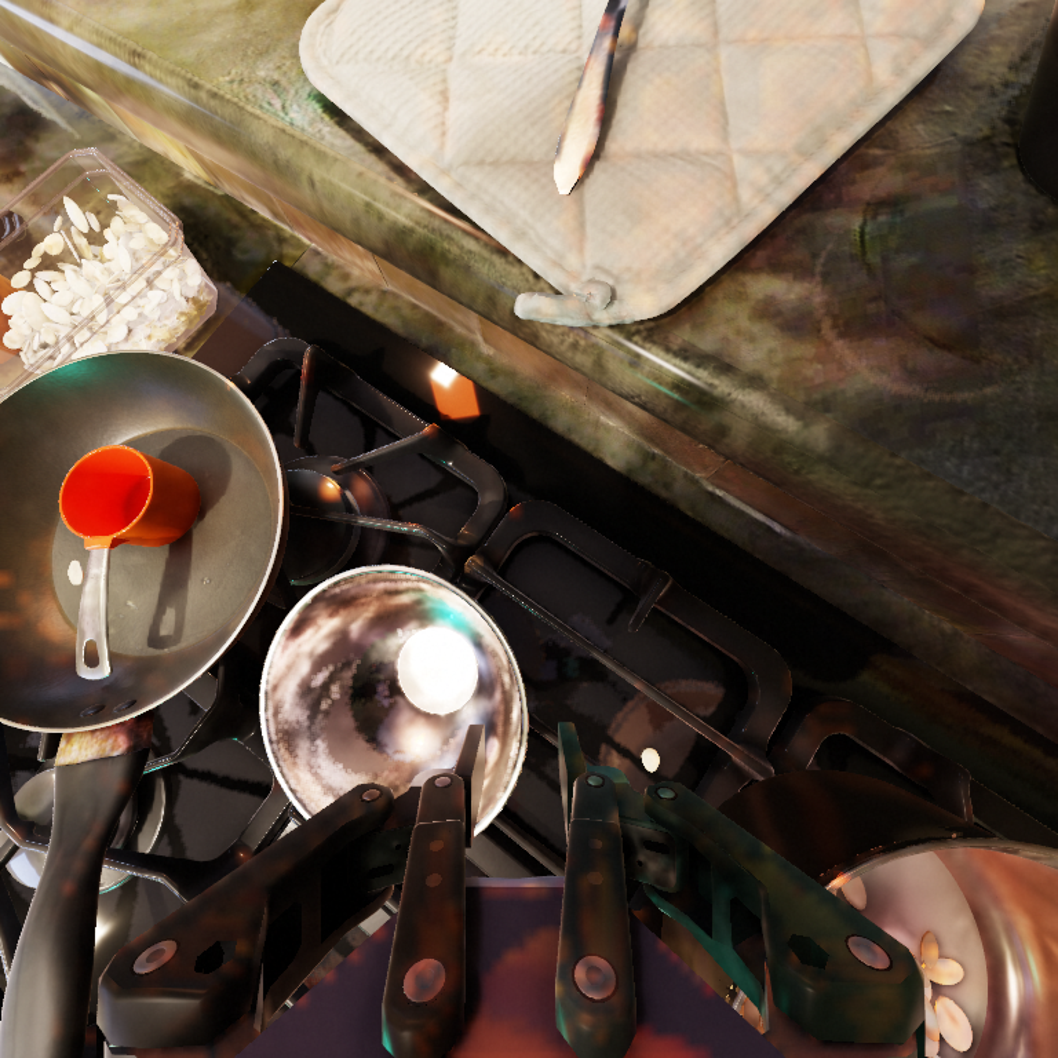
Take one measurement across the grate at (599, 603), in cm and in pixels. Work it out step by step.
Actual size: about 20.8 cm
Edges: (502, 519), (767, 749)
Apparent size = sqrt((767 - 502)^2 + (749 - 519)^2) = 351 px
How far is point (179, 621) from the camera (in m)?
0.248
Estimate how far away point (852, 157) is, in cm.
15.8
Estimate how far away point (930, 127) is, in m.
0.158
